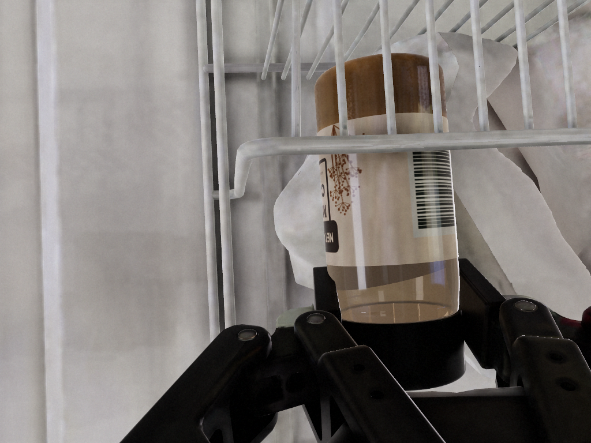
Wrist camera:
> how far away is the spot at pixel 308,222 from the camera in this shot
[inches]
about 7.4 in
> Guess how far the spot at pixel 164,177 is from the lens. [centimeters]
about 23.4 cm
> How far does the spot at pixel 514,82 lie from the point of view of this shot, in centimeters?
about 22.8 cm
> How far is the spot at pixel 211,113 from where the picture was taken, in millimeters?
about 238 mm
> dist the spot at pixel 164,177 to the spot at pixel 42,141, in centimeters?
about 6.4 cm
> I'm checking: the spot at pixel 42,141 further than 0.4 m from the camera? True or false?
false
